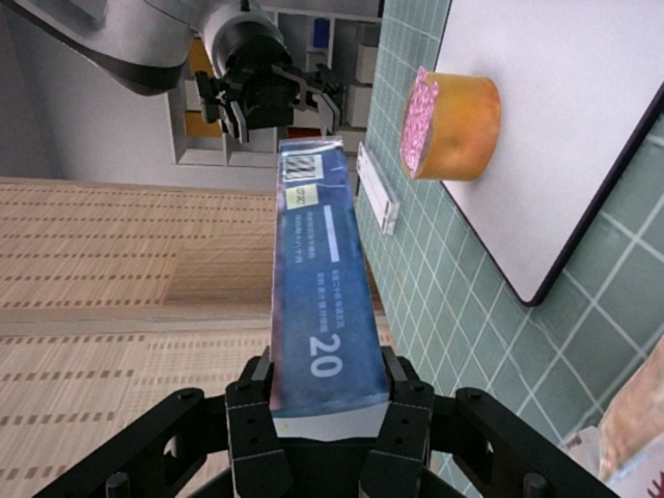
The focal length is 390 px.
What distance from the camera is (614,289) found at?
0.219 meters

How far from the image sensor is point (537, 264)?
273mm

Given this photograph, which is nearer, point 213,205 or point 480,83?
point 480,83

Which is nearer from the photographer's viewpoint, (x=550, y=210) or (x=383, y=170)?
(x=550, y=210)

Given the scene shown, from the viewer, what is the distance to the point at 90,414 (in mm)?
501

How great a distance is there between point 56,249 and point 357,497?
0.895 metres

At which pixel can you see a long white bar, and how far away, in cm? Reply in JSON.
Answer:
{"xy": [380, 184], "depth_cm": 64.6}

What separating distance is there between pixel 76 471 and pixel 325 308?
0.345 ft

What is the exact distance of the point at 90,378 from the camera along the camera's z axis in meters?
0.546

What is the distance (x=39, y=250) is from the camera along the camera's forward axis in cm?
77.4

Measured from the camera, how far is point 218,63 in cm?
43.4

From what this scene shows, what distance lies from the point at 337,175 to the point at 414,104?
0.518 ft

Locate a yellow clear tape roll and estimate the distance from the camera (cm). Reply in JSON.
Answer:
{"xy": [470, 120], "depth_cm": 31.5}

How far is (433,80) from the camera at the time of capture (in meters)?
0.319

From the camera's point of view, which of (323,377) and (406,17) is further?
(406,17)

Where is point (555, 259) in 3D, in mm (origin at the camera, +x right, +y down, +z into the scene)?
(148, 7, 256)

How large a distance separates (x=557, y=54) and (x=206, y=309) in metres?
0.604

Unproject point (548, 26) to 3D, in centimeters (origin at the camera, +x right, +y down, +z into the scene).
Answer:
(14.9, -15.3, 26.5)

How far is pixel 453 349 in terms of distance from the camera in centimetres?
41.5
